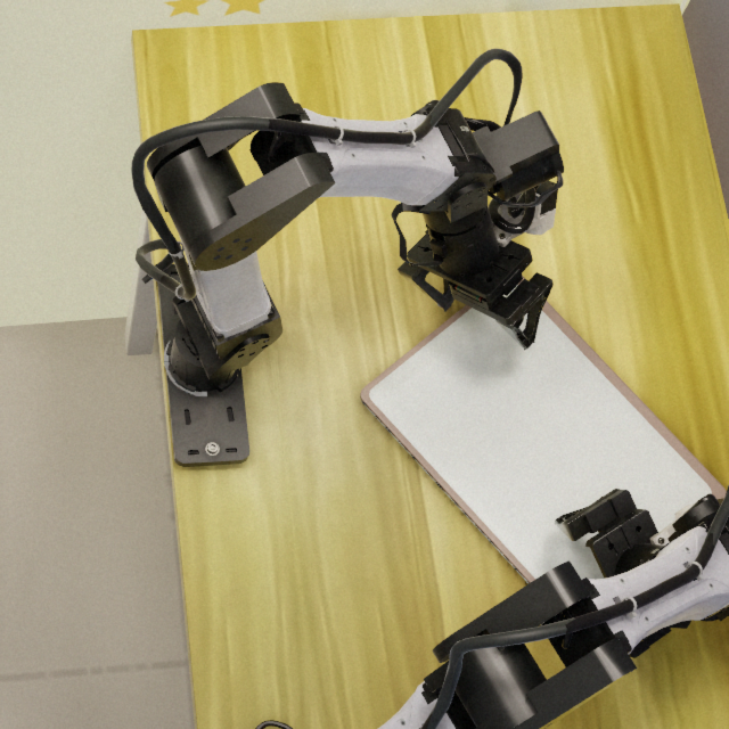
Of the point at column 400, row 727 and the point at column 570, row 450, the camera is closer to the point at column 400, row 727.
As for the point at column 645, row 448 and the point at column 603, row 623, the farther away is the point at column 645, row 448.
Relative to the camera, the point at column 691, row 232 sits at a depth of 2.04 m.
Between the point at column 614, row 654 and the point at column 120, row 366, the object deeper in the scene is the point at column 120, row 366.
